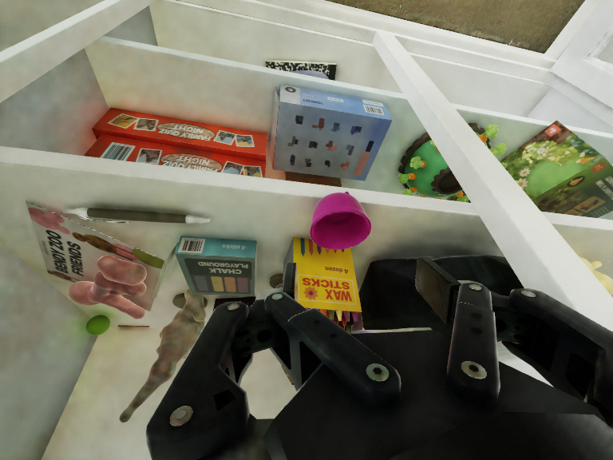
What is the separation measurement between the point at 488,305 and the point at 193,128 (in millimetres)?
510

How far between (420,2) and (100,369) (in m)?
1.09

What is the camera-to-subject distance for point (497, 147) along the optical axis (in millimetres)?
499

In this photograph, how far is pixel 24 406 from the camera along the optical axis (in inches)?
13.64

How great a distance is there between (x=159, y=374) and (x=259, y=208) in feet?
0.86

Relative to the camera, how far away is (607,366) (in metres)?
0.07

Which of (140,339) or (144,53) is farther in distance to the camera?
(140,339)

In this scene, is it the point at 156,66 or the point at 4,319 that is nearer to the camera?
the point at 4,319

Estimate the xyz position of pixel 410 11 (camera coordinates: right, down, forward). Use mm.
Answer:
(278, -583, 694)

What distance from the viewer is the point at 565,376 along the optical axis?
0.09m

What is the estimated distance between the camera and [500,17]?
0.71 metres

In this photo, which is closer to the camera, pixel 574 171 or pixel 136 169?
pixel 136 169

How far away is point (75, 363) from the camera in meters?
0.44

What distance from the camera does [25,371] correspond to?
1.129 feet

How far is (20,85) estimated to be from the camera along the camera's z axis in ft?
0.90

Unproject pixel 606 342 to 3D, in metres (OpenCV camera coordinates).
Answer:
(0.093, 0.035, 0.081)

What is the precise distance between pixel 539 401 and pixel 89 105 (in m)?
0.59
